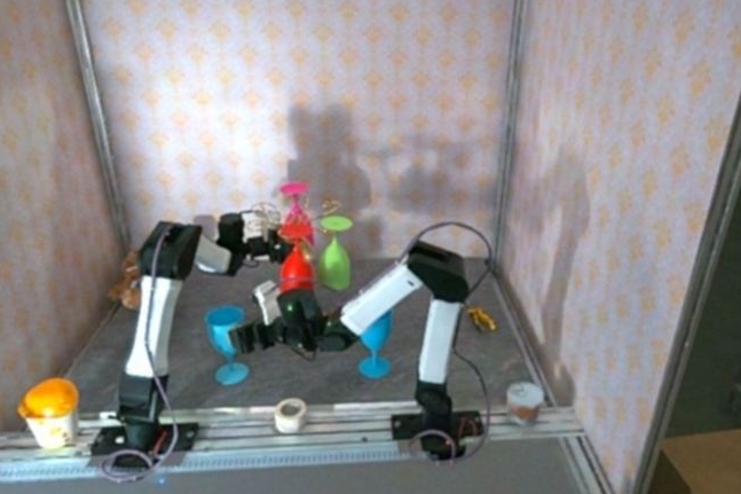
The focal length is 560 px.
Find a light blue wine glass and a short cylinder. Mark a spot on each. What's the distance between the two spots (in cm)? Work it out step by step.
Light blue wine glass: at (228, 318), depth: about 134.2 cm
Short cylinder: at (523, 415), depth: about 122.7 cm
Gap in the image plane: about 70.8 cm
Depth gap = 134.2 - 122.7 = 11.5 cm
Straight-line distance = sqrt(gap in the image plane^2 + depth gap^2) = sqrt(70.8^2 + 11.5^2) = 71.7 cm
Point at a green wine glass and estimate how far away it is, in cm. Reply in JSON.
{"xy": [330, 273], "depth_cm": 138.7}
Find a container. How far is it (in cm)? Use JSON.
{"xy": [57, 431], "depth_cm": 113.1}
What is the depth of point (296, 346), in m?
1.123
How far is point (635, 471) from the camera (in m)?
1.024
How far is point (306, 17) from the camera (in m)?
1.584
